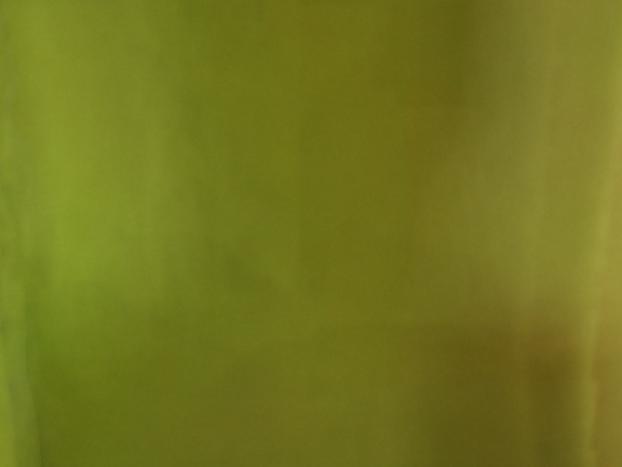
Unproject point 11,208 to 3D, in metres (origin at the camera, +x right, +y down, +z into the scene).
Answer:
(-0.039, -0.003, 0.095)

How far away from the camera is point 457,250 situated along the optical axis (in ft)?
0.314

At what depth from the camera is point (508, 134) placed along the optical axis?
0.299 feet

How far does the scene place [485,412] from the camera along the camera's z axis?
103mm

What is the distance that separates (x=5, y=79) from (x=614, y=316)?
0.085m

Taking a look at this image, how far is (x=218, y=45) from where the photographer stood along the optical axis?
8.9 cm

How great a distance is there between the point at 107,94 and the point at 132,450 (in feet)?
0.167

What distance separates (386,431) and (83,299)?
0.152ft

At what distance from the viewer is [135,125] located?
0.302ft

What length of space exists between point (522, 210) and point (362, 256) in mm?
22

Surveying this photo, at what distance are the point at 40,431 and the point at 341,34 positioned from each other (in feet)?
0.228

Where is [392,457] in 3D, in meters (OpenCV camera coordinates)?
(0.012, 0.033, 0.105)

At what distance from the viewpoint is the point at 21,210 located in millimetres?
95

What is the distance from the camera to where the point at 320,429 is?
0.104m

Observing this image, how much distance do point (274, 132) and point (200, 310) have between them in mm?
27

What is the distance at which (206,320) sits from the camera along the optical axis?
0.099 meters

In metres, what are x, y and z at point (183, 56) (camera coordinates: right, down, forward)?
(-0.016, -0.022, 0.089)

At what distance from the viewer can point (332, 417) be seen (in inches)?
4.06
